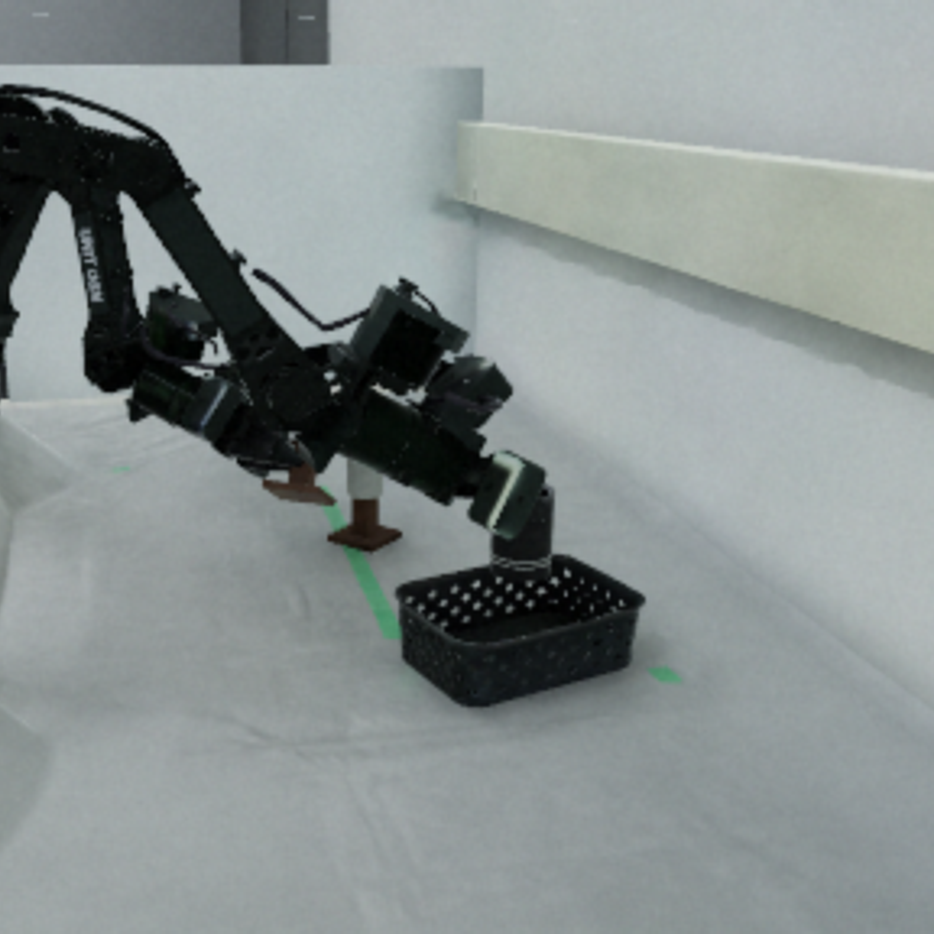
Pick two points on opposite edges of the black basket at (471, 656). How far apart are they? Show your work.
Real size ~ 21.4 cm
Opposite edges: (402, 652), (644, 604)
Size in the image = sqrt((644 - 402)**2 + (652 - 604)**2) = 247 px
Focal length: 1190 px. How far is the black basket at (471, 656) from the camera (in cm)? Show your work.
Distance = focal length * real size / size in the image = 1190 * 21.4 / 247 = 103.1 cm
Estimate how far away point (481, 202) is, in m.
1.835
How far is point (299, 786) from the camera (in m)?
0.862
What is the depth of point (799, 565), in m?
1.120
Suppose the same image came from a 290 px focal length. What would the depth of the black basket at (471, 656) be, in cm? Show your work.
Distance = focal length * real size / size in the image = 290 * 21.4 / 247 = 25.1 cm
